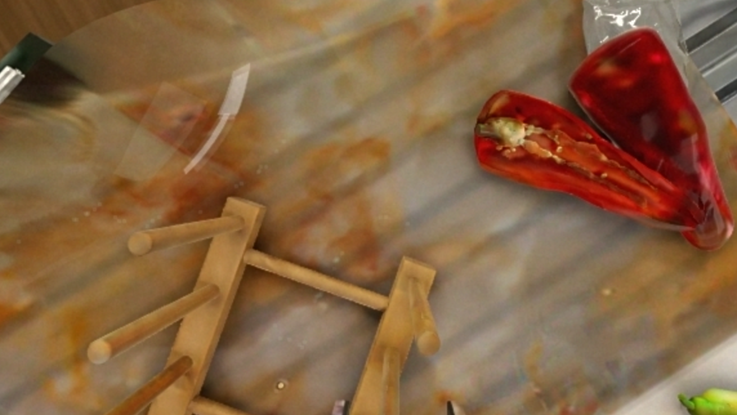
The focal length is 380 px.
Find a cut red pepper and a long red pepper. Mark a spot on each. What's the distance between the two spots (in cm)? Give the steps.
Cut red pepper: at (584, 170), depth: about 22.8 cm
Long red pepper: at (651, 98), depth: about 20.9 cm
Gap across the image: about 4.8 cm
Depth gap = 22.8 - 20.9 = 1.9 cm
Straight-line distance = sqrt(gap across the image^2 + depth gap^2) = sqrt(4.8^2 + 1.9^2) = 5.2 cm
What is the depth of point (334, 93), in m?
0.247
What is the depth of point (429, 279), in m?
0.230
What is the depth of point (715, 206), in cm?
22.1
